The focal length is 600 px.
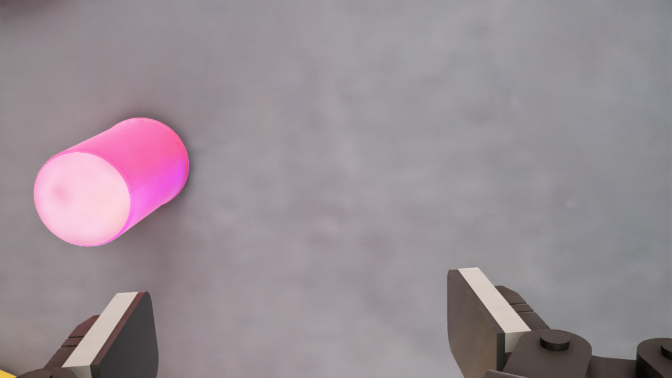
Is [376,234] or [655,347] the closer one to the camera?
[655,347]

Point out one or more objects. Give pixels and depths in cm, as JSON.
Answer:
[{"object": "pink cup", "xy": [69, 201], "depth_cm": 16.8}]

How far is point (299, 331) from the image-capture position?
0.774 feet

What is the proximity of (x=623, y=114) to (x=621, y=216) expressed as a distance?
0.125 ft

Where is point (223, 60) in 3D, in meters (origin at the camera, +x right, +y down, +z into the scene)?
(-0.039, -0.045, 0.212)

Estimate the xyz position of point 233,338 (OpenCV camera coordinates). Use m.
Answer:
(-0.040, 0.059, 0.237)

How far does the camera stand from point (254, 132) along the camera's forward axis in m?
0.218

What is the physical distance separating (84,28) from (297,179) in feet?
0.298

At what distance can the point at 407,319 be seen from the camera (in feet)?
0.768

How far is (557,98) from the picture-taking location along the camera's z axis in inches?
8.41

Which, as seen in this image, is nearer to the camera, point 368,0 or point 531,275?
point 368,0

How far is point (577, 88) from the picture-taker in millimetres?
213

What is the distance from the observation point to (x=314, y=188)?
222 mm

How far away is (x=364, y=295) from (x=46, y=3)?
0.506ft

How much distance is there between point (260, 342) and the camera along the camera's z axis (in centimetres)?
23.7

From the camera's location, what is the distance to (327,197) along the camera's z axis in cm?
22.3

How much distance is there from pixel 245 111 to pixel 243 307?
76 mm

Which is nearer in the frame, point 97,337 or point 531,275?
point 97,337
